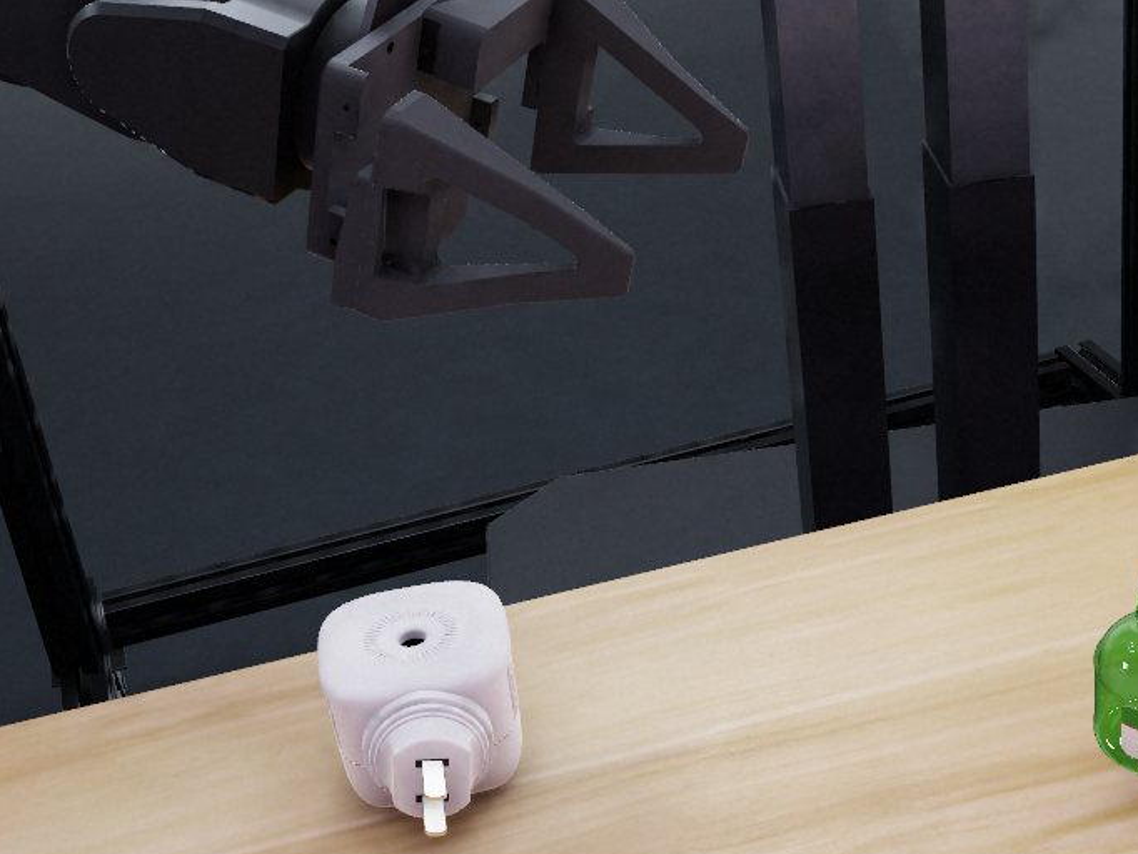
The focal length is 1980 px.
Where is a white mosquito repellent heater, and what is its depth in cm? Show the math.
Location: (461, 738)
Endpoints: (332, 726), (517, 695)
Apparent size = √((517 - 332)² + (726 - 695)²) = 188 px
Physical size ≈ 5.6 cm
Distance = focal length · physical size / apparent size = 1980 · 5.6 / 188 = 59.0 cm
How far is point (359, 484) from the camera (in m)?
2.181
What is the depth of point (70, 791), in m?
0.641
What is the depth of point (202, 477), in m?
2.248
